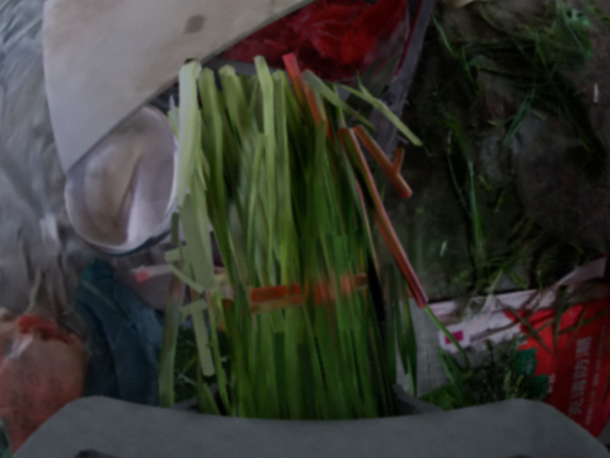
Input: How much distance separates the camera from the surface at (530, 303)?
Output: Roughly 46.3 cm.
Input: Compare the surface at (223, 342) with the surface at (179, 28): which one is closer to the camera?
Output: That would be the surface at (179, 28).
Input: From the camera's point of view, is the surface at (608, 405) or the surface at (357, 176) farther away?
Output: The surface at (608, 405) is deeper.
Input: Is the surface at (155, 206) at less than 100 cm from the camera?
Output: Yes.
